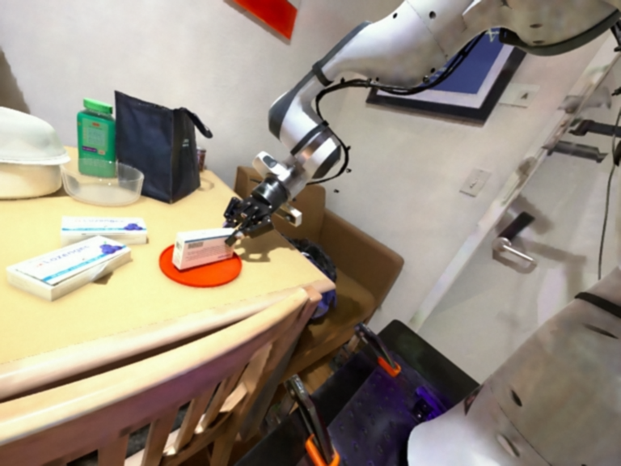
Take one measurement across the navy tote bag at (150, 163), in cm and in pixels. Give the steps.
True size ≈ 25.1 cm
Endpoints: (142, 195), (165, 106)
Size in the image = √((165 - 142)² + (195 - 106)²) = 92 px
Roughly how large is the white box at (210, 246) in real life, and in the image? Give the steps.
True size ≈ 12.1 cm
Endpoints: (173, 251), (235, 244)
Size in the image = √((235 - 173)² + (251 - 244)²) = 62 px
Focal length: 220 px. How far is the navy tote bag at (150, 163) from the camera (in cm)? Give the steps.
Distance from the camera = focal length · true size / size in the image = 220 · 25.1 / 92 = 60.0 cm
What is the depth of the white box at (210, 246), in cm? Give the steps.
Distance from the camera = focal length · true size / size in the image = 220 · 12.1 / 62 = 42.9 cm
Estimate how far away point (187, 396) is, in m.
0.228
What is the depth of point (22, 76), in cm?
66.2
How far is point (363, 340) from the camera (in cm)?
141.0
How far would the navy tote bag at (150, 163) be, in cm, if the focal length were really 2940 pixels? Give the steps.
Distance from the camera = focal length · true size / size in the image = 2940 · 25.1 / 92 = 802.1 cm
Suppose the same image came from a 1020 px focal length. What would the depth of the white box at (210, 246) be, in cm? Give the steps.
Distance from the camera = focal length · true size / size in the image = 1020 · 12.1 / 62 = 199.1 cm
